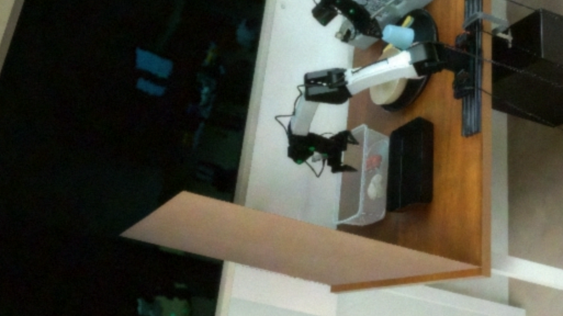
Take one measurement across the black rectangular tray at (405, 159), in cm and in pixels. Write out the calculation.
Real span: about 27.6 cm
Edge pixels: (409, 120), (409, 210)
Apparent span = 210 - 120 = 90 px
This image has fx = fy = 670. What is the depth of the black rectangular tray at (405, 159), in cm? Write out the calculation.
Distance = focal length * real span / apparent span = 670 * 27.6 / 90 = 205.5 cm
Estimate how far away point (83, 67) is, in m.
2.411
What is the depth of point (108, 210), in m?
2.262
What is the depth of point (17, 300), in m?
2.083
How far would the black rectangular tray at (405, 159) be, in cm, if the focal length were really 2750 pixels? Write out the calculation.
Distance = focal length * real span / apparent span = 2750 * 27.6 / 90 = 843.3 cm
